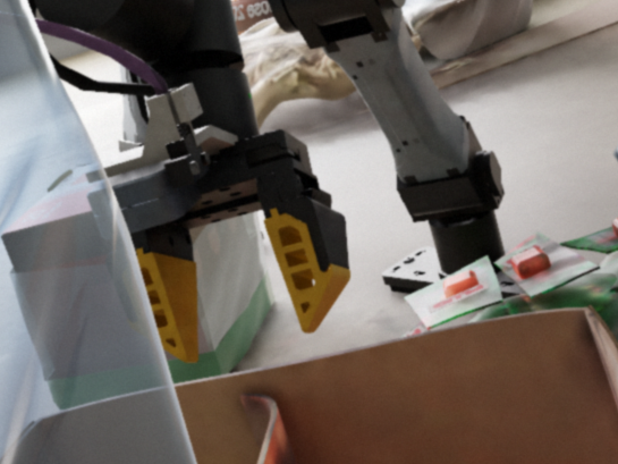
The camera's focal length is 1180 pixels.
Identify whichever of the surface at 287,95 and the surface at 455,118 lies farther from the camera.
The surface at 287,95
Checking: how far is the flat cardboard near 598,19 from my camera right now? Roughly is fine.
Approx. 79 inches
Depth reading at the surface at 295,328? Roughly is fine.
Approx. 46 inches
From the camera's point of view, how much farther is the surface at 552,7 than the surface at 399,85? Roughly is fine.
Approx. 51 inches
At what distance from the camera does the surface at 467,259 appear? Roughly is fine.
Approx. 43 inches
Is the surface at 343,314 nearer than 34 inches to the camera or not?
No
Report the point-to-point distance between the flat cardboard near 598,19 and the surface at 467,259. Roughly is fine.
Approx. 41 inches
